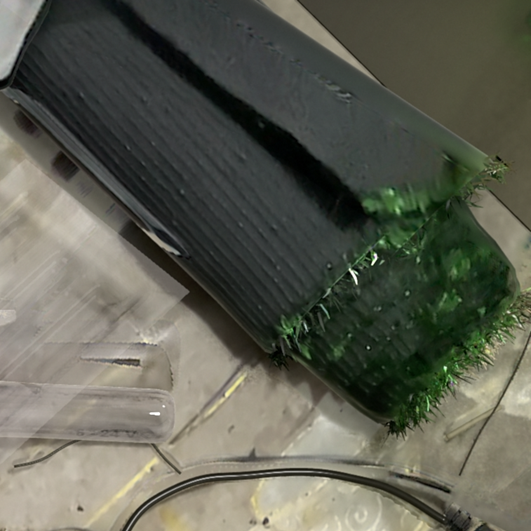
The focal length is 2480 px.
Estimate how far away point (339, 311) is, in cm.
102.9
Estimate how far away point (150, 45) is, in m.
1.033
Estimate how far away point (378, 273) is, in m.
1.025
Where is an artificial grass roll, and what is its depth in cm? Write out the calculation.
Location: (291, 245)
Endpoints: (206, 291), (354, 66)
Apparent span = √((354 − 206)² + (291 − 66)²) = 269 px
True span ≈ 11.3 cm
Distance = focal length × true span / apparent span = 2480 × 11.3 / 269 = 104.2 cm
